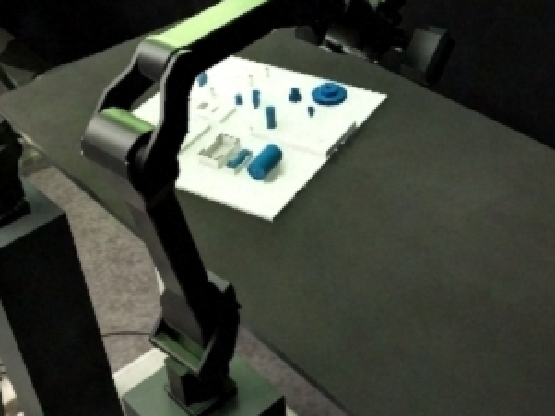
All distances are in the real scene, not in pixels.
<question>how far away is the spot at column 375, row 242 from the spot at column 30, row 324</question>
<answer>They're about 1.9 ft apart.</answer>
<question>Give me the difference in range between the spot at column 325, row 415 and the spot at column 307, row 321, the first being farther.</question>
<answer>Something like 3.1 ft.</answer>
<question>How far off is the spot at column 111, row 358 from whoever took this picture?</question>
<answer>7.3 ft.</answer>
